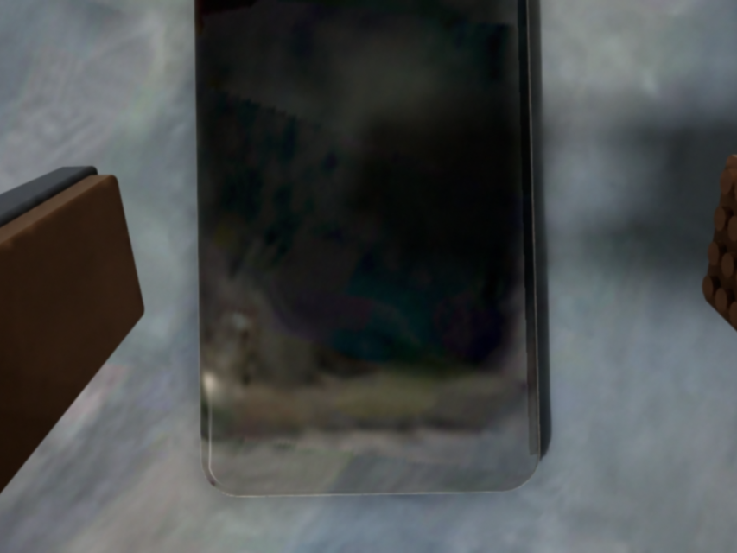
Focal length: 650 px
For the spot at column 84, row 261 and the spot at column 430, row 140, which is farther from the camera?
1: the spot at column 430, row 140 2: the spot at column 84, row 261
1

Is the spot at column 720, row 252 in front of the spot at column 222, row 409, as seen from the camera?
1: No 2: Yes
2

Which one is closer up, the spot at column 104, row 325 or the smartphone at column 396, row 253?
1: the smartphone at column 396, row 253 2: the spot at column 104, row 325
2

